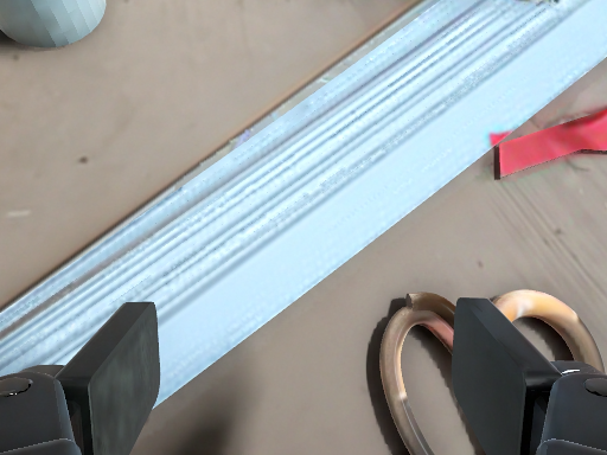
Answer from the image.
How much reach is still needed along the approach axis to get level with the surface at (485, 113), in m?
That'd be 0.094 m.
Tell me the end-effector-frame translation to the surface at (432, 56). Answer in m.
Measured from the fingertips in the gripper's own frame, the surface at (432, 56) lies 0.049 m right, 0.070 m up and 0.105 m forward.
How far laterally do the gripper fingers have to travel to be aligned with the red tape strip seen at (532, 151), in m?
Roughly 0.085 m right.
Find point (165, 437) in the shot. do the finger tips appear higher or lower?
In the shot, the finger tips appear higher than point (165, 437).
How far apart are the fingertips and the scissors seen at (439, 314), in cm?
Looks like 7.1 cm.
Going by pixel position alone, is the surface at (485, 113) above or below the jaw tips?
In the image, the surface at (485, 113) is above the jaw tips.
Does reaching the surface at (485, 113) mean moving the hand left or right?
The surface at (485, 113)? right.
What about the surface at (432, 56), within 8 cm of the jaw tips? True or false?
false
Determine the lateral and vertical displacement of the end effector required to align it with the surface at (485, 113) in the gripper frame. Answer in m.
In the gripper's frame, pointing the fingers straight at the surface at (485, 113) calls for a shift of 0.068 m right and 0.049 m up.
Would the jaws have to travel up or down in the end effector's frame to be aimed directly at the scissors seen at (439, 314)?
Go down.
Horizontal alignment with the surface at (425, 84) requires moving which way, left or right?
Right!
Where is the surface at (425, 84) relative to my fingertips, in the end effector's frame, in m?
Move 0.045 m right, 0.059 m up and 0.098 m forward.
